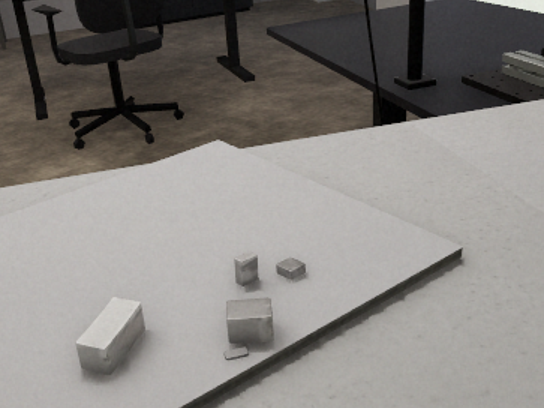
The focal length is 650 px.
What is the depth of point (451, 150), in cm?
59.9
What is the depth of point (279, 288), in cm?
41.4
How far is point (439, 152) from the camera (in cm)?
59.9
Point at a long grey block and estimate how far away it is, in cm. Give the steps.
Position in the image: (123, 333)
Endpoints: (85, 368), (137, 301)
Size in the image = sqrt((137 - 85)^2 + (368 - 301)^2) = 85 px
Physical size ≈ 4.9 cm
Distance = focal length * physical size / size in the image = 650 * 4.9 / 85 = 37.5 cm
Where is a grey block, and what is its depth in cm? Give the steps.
Position in the image: (243, 318)
Endpoints: (226, 322), (272, 319)
Size in the image = sqrt((272 - 226)^2 + (322 - 319)^2) = 46 px
Physical size ≈ 2.6 cm
Distance = focal length * physical size / size in the image = 650 * 2.6 / 46 = 36.7 cm
